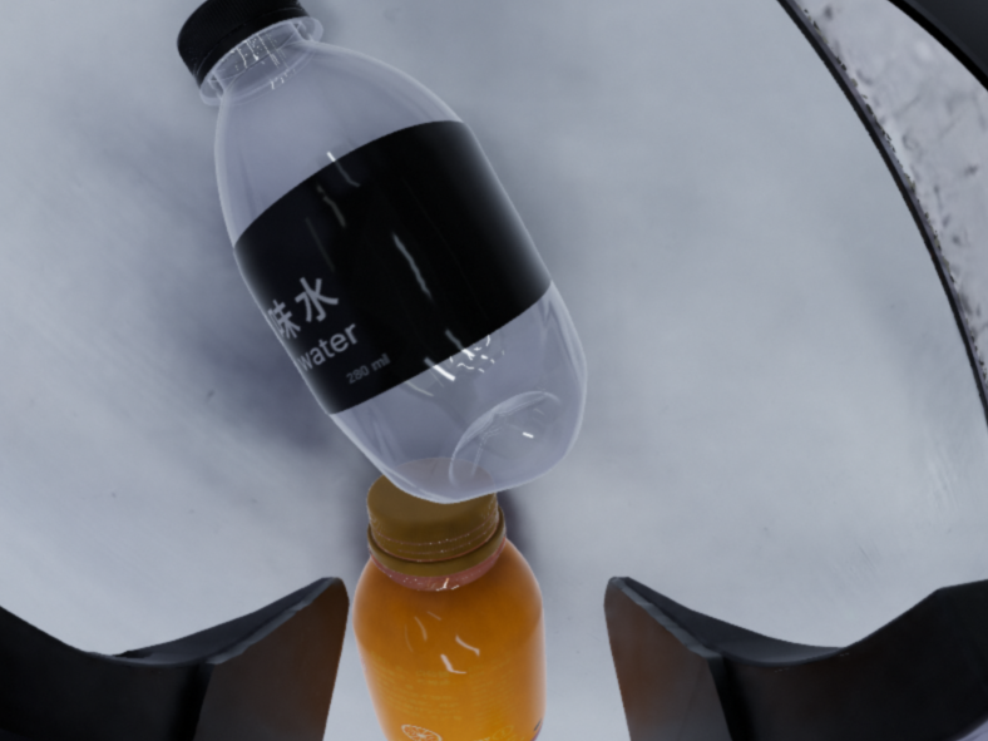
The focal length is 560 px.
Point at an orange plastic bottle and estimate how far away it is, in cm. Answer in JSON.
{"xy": [421, 656], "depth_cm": 15.2}
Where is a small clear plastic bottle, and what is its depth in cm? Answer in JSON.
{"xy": [345, 287], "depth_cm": 9.6}
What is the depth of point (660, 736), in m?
0.098
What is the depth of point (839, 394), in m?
0.182
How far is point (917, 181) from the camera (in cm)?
13.9
